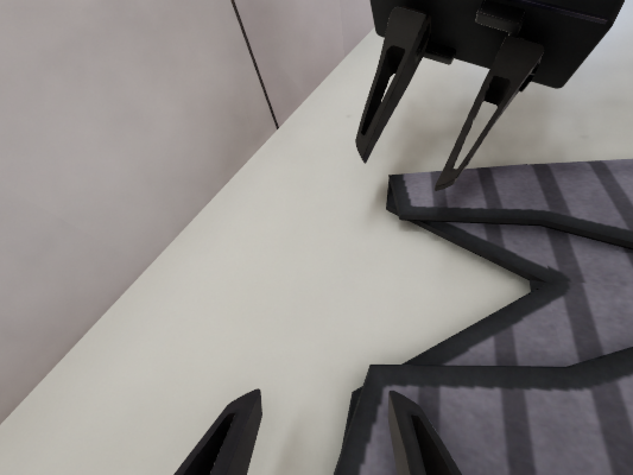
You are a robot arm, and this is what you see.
For the point at [583, 439] and the point at [50, 52], whose distance to the camera is larger? Answer: Probably the point at [50, 52].
Let me know the depth of the point at [276, 24]. Use cm. Answer: About 27.4 cm.
Estimate how far from the lens the point at [31, 299] is. Use cm. Answer: It's about 15.8 cm away.
Estimate how far from the lens the point at [122, 140] is. Use cm. Answer: 18.1 cm from the camera.
Would the point at [208, 240] be more than 50 cm from the camera in this shot? Answer: no
Please tell me the depth of the point at [95, 437] as seen from the camera. Use cm. Answer: About 13.6 cm.
